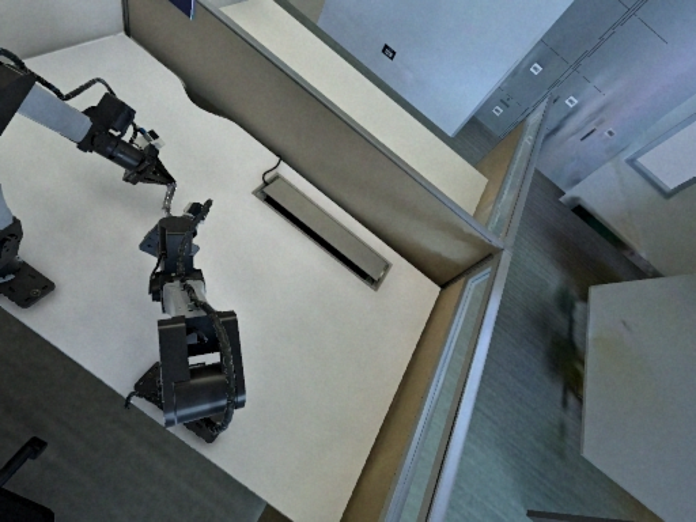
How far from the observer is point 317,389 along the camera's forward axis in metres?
0.891

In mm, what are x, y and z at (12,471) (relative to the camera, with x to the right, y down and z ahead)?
(-988, 620, 1039)

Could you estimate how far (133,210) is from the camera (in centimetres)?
90.6

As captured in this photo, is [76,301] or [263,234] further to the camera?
[263,234]

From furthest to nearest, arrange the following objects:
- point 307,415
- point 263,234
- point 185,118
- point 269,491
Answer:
point 185,118 > point 263,234 > point 307,415 > point 269,491

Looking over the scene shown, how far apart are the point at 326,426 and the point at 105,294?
59.6 cm

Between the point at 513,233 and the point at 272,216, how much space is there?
749 millimetres

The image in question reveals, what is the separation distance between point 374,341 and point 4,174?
3.274ft

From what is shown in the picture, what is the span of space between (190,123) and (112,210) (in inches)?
15.71

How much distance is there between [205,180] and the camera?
3.415ft

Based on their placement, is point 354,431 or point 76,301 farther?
point 354,431

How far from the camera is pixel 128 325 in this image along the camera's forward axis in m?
0.779

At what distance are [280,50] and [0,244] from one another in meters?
1.271

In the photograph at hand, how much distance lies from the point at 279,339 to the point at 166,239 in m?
0.400

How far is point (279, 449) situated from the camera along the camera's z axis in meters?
0.791

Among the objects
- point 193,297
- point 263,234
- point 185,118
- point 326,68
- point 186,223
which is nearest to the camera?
point 193,297

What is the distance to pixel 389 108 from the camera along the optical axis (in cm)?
165.7

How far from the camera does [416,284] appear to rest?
3.948 ft

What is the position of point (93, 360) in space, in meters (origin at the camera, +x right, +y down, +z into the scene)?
(-0.523, 0.205, 0.722)

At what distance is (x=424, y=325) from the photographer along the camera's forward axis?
1.135 m

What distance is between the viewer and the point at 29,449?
1078mm

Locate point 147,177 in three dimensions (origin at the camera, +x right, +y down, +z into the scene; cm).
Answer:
(-48.5, -20.2, 85.1)

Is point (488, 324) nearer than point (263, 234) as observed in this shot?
Yes
